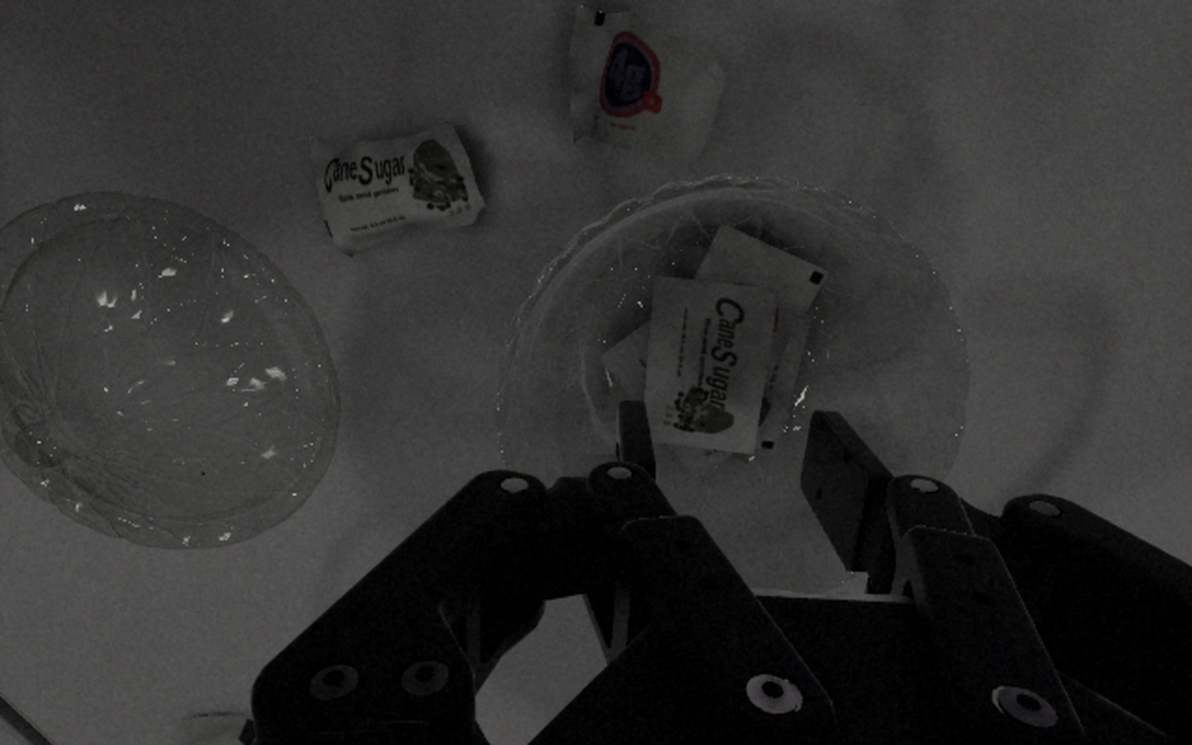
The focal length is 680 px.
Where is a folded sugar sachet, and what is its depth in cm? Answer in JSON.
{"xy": [654, 95], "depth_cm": 19.9}
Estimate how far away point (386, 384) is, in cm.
23.4
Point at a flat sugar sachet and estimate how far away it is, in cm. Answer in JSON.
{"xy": [745, 269], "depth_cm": 20.0}
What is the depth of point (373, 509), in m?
0.250
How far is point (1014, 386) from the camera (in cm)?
23.2
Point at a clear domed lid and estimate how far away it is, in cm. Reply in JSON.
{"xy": [146, 440], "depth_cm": 20.4}
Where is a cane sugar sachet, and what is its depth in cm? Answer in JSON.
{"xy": [356, 176], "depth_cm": 20.2}
